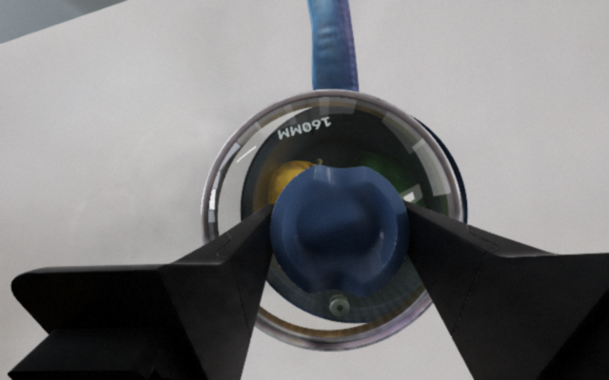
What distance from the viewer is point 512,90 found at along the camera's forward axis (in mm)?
239

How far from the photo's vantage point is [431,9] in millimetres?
243

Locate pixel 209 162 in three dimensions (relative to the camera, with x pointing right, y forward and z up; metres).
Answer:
(-0.115, 0.250, 0.033)

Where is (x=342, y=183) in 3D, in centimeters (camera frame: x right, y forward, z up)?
(1.7, 9.6, 0.3)

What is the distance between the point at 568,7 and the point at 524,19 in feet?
0.166

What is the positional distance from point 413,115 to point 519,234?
18.2 cm

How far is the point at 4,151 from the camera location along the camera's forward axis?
258 mm

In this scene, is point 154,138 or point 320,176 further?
point 154,138

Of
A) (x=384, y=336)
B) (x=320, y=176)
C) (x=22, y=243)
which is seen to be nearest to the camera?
(x=320, y=176)

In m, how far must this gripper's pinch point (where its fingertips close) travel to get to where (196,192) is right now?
0.202

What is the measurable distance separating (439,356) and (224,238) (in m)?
0.304

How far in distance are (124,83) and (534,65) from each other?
489 mm

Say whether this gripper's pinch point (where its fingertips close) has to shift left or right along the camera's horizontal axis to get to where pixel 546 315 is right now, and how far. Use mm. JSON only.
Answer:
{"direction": "right", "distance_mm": 37}

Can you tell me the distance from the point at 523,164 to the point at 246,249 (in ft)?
1.061

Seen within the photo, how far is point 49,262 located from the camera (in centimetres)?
25.5

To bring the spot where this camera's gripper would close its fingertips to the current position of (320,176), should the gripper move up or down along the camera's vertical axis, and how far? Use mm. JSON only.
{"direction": "up", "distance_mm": 17}

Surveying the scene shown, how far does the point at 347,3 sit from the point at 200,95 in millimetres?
190

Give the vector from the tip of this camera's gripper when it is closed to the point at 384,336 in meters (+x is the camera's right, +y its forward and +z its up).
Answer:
(0.038, 0.023, -0.083)

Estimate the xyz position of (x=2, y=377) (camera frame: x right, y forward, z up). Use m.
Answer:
(-0.373, 0.255, -0.232)

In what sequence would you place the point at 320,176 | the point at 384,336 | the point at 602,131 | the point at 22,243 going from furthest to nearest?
the point at 22,243 → the point at 602,131 → the point at 384,336 → the point at 320,176

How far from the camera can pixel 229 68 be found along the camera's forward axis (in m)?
0.250

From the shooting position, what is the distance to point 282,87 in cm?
24.8

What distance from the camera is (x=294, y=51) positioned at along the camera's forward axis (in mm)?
248

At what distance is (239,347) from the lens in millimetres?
65

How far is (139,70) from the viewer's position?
0.254 metres

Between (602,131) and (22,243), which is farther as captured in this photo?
(22,243)

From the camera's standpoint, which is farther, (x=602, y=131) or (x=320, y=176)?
(x=602, y=131)
